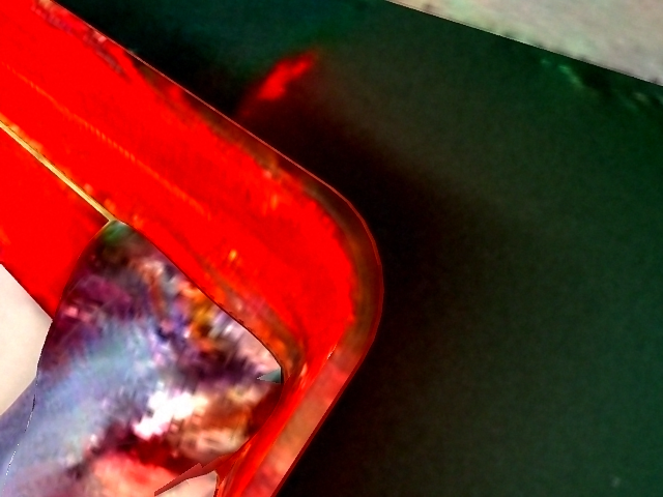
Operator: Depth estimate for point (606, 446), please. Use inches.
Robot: 12.5
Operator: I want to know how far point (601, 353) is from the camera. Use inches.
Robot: 12.7
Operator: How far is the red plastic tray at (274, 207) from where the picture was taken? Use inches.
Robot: 10.9
